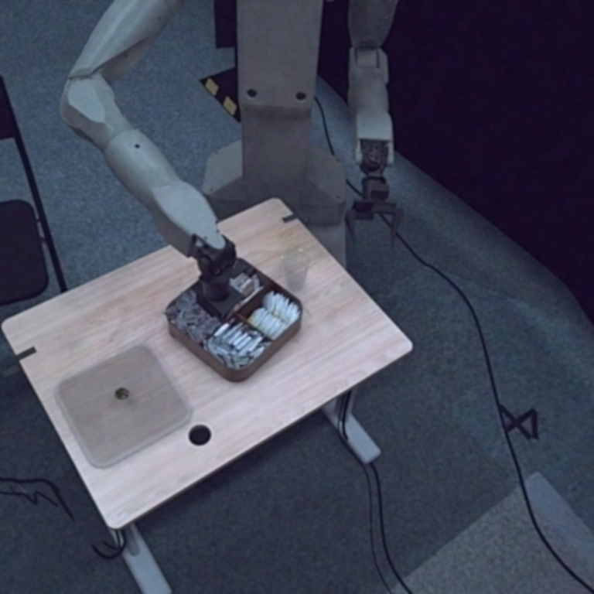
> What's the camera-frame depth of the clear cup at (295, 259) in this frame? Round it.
174 centimeters.
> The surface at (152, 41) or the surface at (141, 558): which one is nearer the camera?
It's the surface at (152, 41).
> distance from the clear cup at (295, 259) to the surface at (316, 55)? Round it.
About 49 centimeters.
